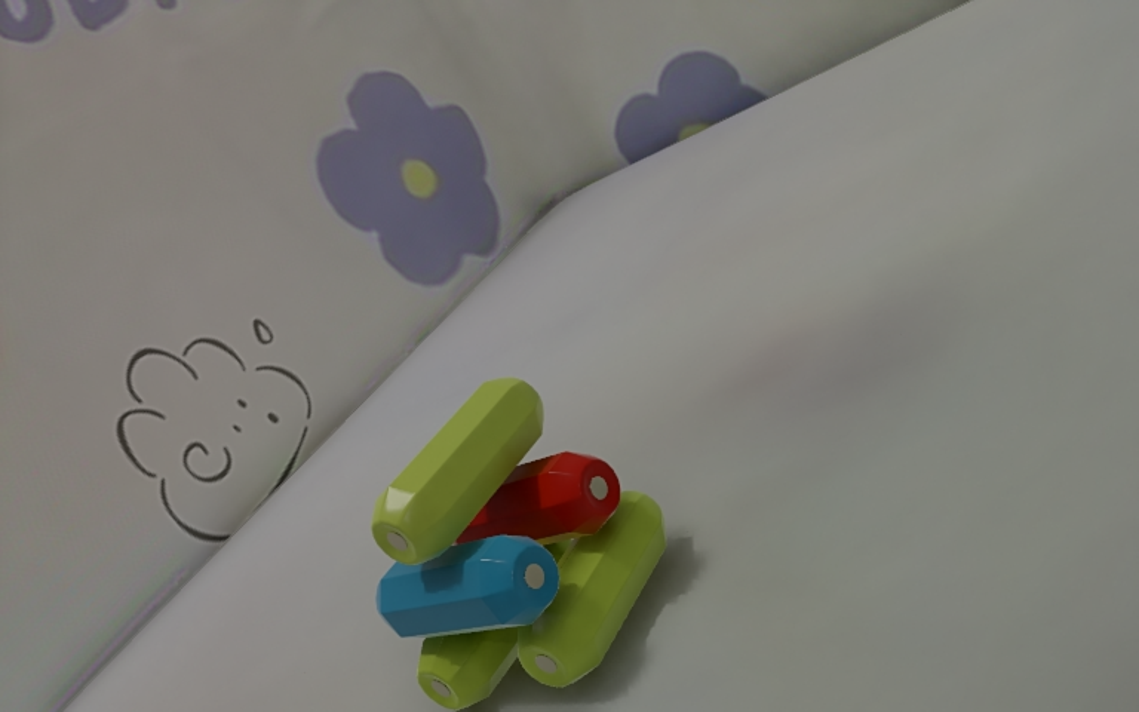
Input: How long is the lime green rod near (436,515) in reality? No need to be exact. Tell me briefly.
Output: Taking its longest dimension, the lime green rod near (436,515) measures about 5 cm.
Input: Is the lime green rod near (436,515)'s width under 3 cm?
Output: yes
